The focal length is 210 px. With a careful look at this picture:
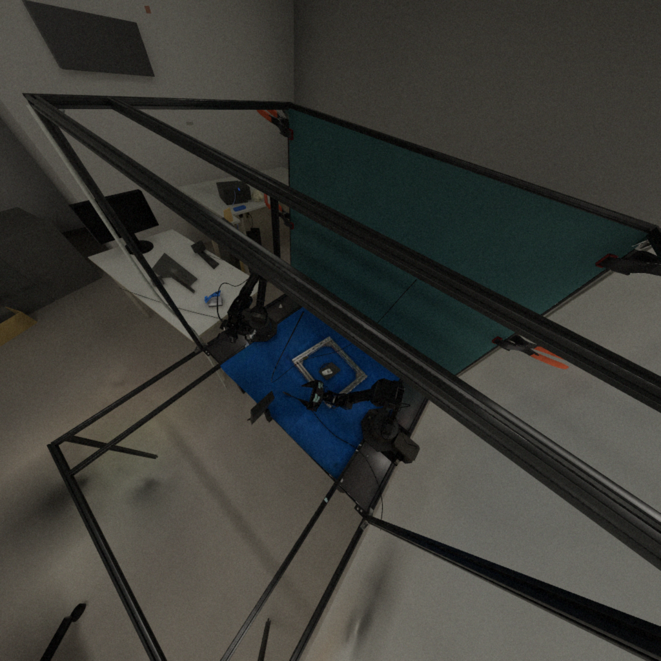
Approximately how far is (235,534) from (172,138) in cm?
192.4

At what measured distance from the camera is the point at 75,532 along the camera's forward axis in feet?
4.017

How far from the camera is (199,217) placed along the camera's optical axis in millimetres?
240

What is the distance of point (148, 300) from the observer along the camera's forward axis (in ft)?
4.656

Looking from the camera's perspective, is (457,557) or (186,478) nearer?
(457,557)

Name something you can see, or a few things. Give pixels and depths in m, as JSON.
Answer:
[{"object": "grey angular plate", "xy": [170, 268], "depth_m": 1.616}]

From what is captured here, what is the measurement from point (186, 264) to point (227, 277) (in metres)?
0.367

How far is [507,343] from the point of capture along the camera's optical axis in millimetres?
804

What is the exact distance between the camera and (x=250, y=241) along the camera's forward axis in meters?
0.225

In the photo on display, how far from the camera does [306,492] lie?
1.482 meters

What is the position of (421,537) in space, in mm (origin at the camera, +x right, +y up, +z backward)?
(214, -485, -486)

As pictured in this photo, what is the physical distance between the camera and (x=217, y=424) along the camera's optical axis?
1.662 metres

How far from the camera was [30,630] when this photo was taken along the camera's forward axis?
1.019 meters

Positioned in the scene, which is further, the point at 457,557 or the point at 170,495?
the point at 170,495

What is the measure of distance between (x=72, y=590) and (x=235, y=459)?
903 millimetres

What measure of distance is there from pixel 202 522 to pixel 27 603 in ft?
2.626

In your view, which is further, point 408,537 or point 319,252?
point 319,252

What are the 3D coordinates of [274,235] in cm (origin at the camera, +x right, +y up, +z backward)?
(-10.8, 18.1, -39.6)
